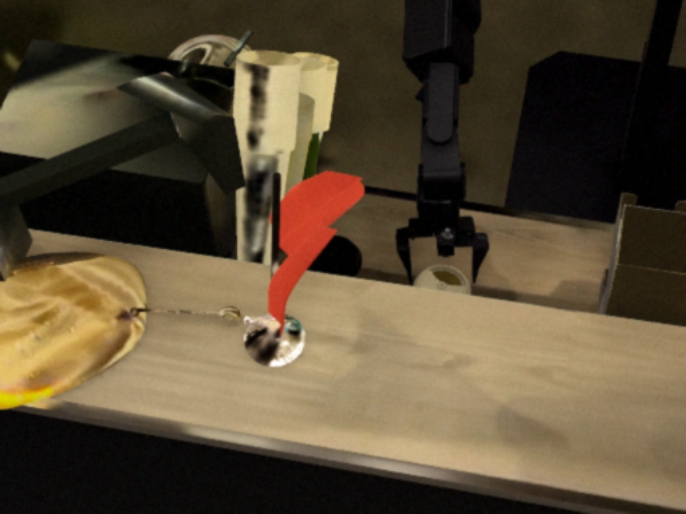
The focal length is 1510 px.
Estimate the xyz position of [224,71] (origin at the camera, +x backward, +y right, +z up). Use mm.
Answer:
(-2237, -175, 274)

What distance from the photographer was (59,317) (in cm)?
204.0

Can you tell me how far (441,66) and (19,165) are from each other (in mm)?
683

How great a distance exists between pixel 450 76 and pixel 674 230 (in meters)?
0.495

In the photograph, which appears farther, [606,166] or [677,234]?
[606,166]

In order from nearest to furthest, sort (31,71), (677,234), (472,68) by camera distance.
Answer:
(677,234) → (31,71) → (472,68)

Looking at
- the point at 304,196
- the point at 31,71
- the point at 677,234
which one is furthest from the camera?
the point at 31,71

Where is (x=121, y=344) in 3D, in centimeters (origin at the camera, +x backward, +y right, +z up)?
(-203.9, -29.9, -11.8)

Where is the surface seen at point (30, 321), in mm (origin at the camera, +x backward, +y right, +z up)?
(-2036, -421, -87)

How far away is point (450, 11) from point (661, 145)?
3.411ft

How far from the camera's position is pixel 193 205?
2.170 meters

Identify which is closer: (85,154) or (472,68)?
(85,154)

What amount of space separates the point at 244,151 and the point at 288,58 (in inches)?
5.86

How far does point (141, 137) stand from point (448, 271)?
643 mm

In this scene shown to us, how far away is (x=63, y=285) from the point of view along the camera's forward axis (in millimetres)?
2073

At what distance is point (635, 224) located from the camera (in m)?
2.077

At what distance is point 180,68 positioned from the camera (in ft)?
7.355

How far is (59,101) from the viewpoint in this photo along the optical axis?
2212 mm

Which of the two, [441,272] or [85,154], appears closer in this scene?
[85,154]

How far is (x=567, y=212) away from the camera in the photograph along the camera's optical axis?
320.9cm

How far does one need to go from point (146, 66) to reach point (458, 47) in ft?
1.667

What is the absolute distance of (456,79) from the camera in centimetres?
240.2

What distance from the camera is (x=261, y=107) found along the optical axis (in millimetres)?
2099
